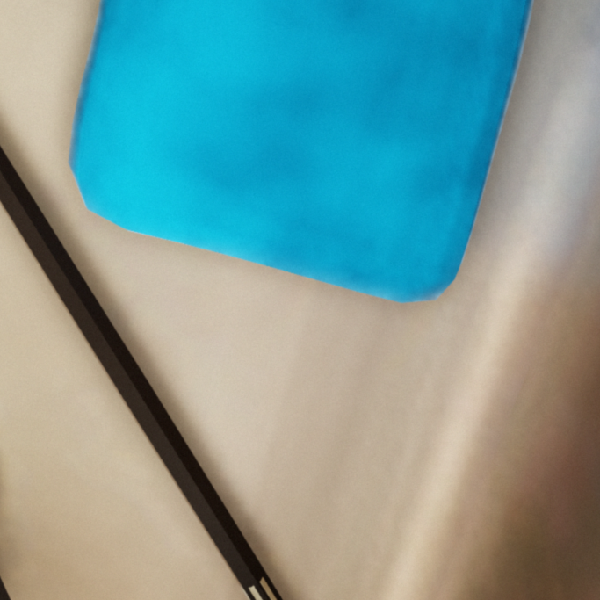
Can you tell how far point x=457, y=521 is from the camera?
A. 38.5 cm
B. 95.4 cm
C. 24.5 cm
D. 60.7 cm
C
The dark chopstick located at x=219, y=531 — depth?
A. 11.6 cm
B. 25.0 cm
B
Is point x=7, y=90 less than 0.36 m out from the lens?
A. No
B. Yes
B
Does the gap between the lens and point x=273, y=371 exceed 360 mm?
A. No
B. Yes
A
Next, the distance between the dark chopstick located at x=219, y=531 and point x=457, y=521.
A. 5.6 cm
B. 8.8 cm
A
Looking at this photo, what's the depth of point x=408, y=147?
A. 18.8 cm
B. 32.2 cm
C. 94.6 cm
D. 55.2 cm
A
